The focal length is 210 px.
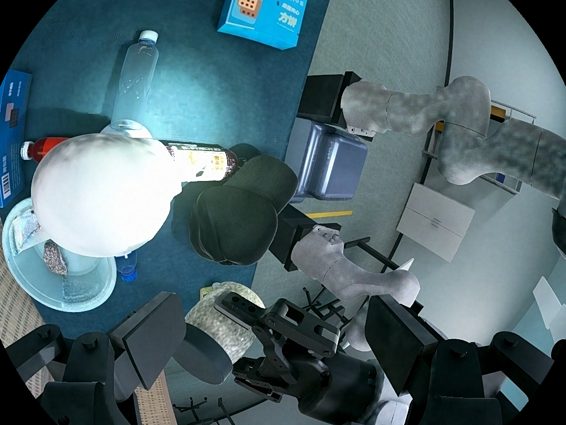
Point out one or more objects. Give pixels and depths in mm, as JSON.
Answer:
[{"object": "black cap", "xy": [255, 192], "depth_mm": 411}, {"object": "clear bottle", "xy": [137, 76], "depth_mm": 227}]

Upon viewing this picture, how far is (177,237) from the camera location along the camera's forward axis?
1.487 feet

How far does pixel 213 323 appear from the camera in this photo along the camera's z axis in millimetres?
153

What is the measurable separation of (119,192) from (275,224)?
0.32 meters

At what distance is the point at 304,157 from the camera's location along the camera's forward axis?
66.7 centimetres

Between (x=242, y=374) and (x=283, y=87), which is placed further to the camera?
(x=283, y=87)

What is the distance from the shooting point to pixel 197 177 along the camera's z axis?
358mm

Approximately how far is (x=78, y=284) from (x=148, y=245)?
0.686 ft

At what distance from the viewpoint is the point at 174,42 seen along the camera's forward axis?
26.9 centimetres

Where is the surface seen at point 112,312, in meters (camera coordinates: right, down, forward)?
(-0.468, 0.275, 0.408)

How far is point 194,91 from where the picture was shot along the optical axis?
34.1 centimetres

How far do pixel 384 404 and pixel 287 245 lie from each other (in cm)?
60.1

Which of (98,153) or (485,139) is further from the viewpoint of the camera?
(485,139)

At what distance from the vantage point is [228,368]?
5.47 inches

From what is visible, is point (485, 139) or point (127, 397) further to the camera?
point (485, 139)

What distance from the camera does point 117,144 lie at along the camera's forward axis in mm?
147

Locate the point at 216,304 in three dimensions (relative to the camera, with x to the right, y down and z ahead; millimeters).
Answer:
(-55, 76, 160)

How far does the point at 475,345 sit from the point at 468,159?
47.7 cm
